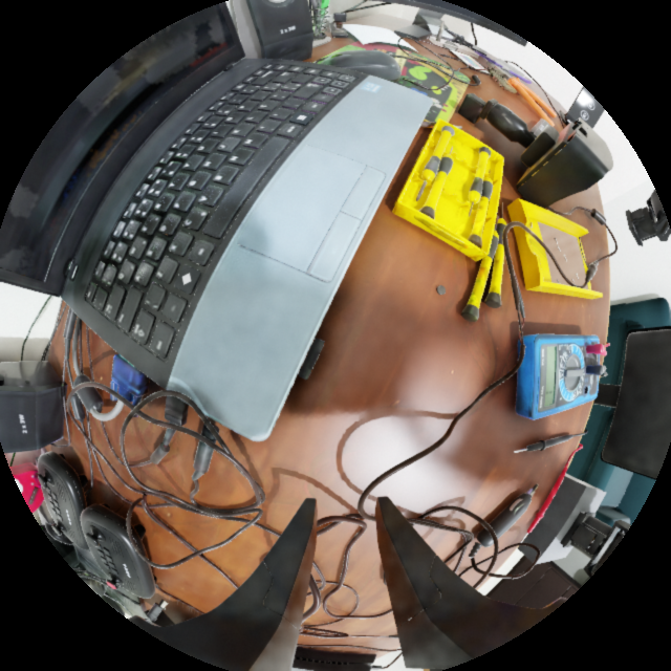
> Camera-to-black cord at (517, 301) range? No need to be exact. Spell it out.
twelve centimetres
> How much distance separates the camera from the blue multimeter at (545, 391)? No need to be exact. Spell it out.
fourteen centimetres
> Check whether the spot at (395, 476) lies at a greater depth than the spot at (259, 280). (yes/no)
yes
